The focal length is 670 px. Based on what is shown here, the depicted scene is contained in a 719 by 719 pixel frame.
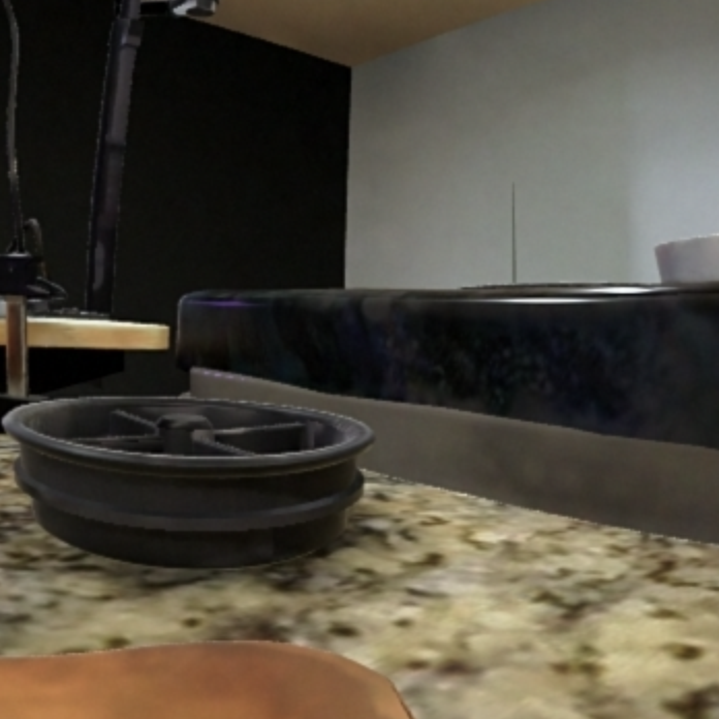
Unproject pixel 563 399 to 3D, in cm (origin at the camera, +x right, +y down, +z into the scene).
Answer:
(5.2, 1.1, 16.9)

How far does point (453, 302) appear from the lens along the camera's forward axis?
0.20m

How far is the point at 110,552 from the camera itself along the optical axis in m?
0.12

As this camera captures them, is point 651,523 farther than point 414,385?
No

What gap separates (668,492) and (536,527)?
0.108ft

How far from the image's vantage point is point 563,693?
8.3 cm

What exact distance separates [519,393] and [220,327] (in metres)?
0.17

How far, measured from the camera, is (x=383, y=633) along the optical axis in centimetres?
10.4

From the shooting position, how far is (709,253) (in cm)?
54.7

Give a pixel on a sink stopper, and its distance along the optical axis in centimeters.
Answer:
[153,505], 12.0 centimeters

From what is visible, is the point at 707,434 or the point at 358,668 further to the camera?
the point at 707,434

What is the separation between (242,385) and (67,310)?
0.46 metres

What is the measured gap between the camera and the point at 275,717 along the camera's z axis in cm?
4.6

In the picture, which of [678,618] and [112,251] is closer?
[678,618]

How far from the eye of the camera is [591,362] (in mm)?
161

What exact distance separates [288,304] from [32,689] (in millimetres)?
211

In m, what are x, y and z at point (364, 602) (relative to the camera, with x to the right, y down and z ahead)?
(0.001, 0.044, 0.117)

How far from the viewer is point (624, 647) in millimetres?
93
